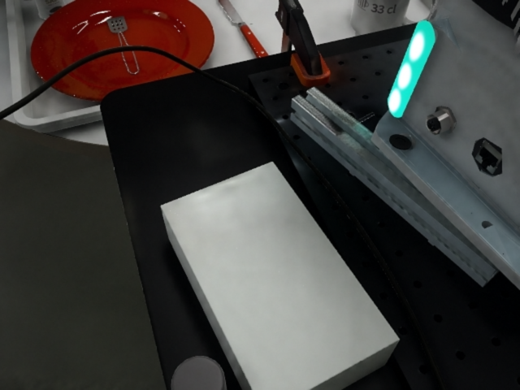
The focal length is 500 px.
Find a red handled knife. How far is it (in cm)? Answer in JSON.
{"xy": [254, 41], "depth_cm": 73.4}
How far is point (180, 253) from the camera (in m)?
0.33
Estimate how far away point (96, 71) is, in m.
0.70
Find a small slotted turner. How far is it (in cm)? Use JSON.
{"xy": [125, 26], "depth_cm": 76.4}
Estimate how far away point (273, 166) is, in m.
0.36
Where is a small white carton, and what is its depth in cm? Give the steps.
Location: (276, 261)
Opposite edges: (208, 319), (338, 253)
Apparent span = sqrt((338 - 208)^2 + (319 - 253)^2) = 146 px
Actual span ≈ 9.0 cm
Distance = focal length * actual span / apparent span = 500 * 9.0 / 146 = 30.8 cm
